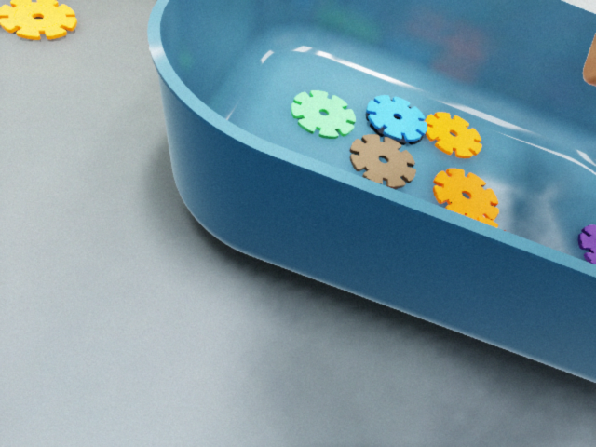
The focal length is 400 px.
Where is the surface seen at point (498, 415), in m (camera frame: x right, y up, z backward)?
(0.066, -0.064, -0.133)

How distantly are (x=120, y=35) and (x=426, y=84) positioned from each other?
0.529 ft

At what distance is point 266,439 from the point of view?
11.3 centimetres

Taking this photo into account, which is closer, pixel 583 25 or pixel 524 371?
pixel 524 371

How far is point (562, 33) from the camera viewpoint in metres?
0.19

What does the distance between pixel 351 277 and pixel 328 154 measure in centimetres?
7.5

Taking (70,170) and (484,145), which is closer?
(70,170)

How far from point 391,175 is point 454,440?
0.10 metres

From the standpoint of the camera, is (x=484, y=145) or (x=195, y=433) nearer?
(x=195, y=433)

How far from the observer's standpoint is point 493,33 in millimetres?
200

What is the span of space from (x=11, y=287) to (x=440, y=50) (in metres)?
0.22

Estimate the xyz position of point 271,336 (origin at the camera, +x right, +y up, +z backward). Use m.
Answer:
(-0.009, -0.037, -0.130)

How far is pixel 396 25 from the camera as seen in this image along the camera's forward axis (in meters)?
0.21

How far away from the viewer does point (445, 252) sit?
9.9 centimetres

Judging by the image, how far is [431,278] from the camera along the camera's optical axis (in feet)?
0.36

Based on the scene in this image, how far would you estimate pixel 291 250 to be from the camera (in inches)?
4.74

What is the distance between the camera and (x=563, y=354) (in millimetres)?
124
